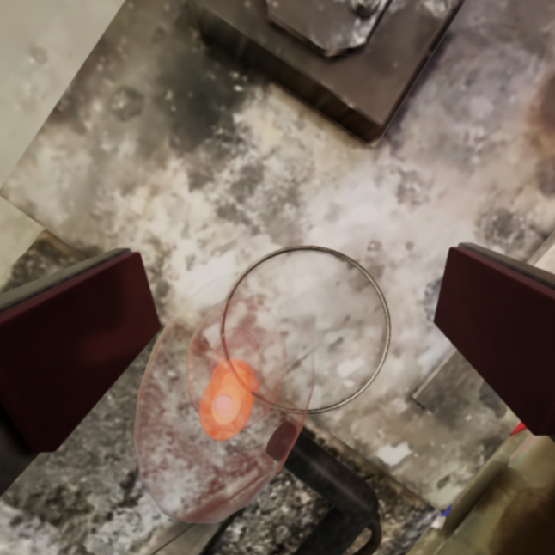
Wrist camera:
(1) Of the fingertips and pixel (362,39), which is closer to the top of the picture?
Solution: Pixel (362,39)
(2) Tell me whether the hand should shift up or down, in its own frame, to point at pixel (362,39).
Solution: Up
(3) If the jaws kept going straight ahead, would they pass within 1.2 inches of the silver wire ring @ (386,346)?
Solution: No
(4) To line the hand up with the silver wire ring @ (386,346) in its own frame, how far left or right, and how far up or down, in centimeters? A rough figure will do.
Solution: 3 centimeters to the right; 3 centimeters down
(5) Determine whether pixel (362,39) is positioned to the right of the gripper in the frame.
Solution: Yes
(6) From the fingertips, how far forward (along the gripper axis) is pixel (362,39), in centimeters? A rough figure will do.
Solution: Approximately 3 centimeters
